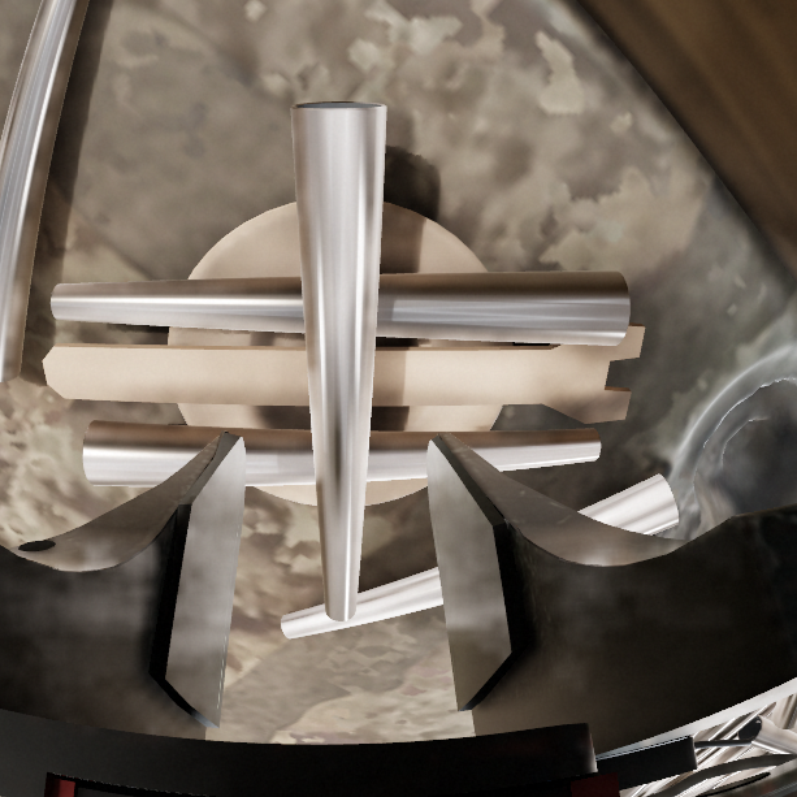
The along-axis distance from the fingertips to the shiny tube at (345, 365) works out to 1.3cm.
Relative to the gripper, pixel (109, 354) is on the left.
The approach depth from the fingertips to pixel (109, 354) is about 3.5cm.
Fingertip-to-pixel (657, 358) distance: 11.8cm.
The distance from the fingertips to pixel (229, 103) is 9.1cm.
